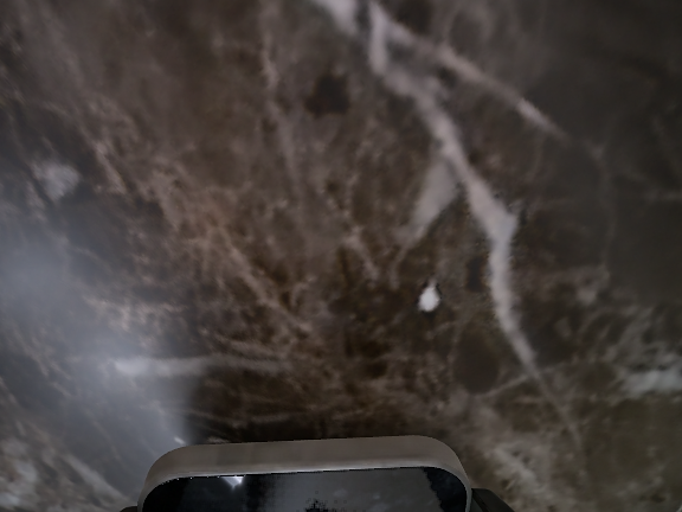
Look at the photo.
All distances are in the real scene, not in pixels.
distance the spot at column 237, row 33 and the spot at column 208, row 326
0.061 metres.
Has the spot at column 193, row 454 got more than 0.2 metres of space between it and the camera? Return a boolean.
False
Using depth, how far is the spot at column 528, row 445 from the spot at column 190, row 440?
0.092 metres.
